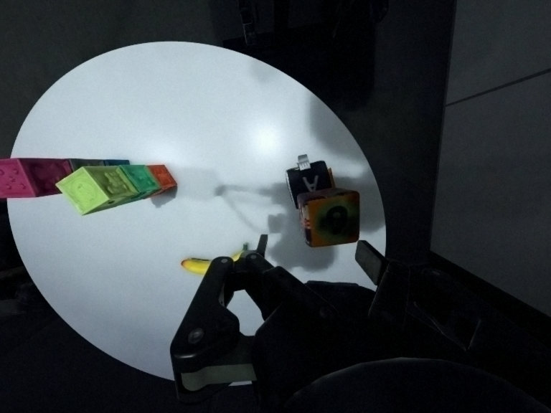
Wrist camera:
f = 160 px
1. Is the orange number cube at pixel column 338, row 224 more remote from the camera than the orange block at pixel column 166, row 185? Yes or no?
No.
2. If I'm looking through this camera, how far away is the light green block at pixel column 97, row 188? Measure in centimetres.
22.6 centimetres.
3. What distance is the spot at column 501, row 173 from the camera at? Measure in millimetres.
760 millimetres.
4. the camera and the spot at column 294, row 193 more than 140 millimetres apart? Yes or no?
Yes.
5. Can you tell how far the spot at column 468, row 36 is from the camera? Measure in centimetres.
80.7 centimetres.
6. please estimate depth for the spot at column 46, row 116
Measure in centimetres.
34.8 centimetres.
